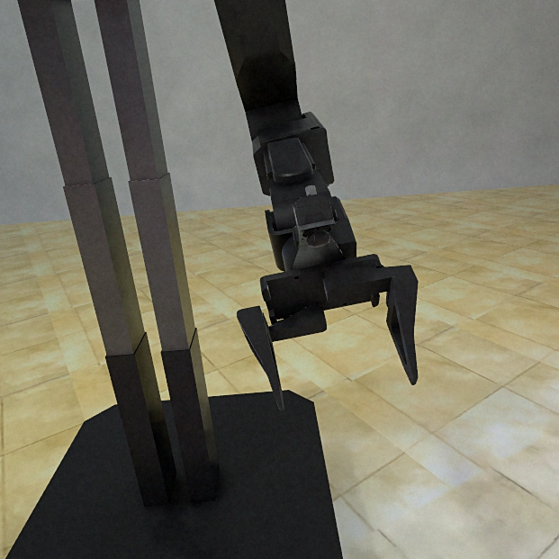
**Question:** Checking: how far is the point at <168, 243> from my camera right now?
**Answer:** 64.1 cm.

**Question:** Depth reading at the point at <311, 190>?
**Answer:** 30.8 cm.

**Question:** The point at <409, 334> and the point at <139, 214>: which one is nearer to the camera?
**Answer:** The point at <409, 334>.

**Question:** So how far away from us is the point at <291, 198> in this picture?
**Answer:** 40.6 cm.

